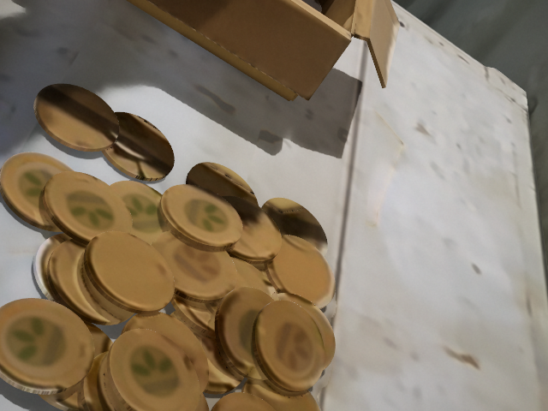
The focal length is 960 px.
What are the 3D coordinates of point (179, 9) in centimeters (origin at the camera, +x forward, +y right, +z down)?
(66.3, -6.5, -13.5)

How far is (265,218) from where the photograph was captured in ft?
2.069

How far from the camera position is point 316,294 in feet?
2.029

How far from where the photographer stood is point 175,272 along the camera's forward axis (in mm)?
555

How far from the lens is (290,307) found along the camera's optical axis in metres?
0.576

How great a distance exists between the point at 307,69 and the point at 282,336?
0.718 ft

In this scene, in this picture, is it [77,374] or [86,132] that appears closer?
[77,374]

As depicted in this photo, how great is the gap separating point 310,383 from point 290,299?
5.8 centimetres

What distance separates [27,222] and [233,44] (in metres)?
0.221

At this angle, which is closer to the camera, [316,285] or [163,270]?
[163,270]

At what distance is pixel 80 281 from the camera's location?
0.514m

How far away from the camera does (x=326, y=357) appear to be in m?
0.587

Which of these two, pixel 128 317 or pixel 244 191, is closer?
pixel 128 317

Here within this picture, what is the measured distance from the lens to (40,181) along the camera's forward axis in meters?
0.547

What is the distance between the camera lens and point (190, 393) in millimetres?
501

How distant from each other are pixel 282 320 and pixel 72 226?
13.4 centimetres

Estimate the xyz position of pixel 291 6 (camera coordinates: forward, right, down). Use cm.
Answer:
(68.7, 1.3, -14.2)
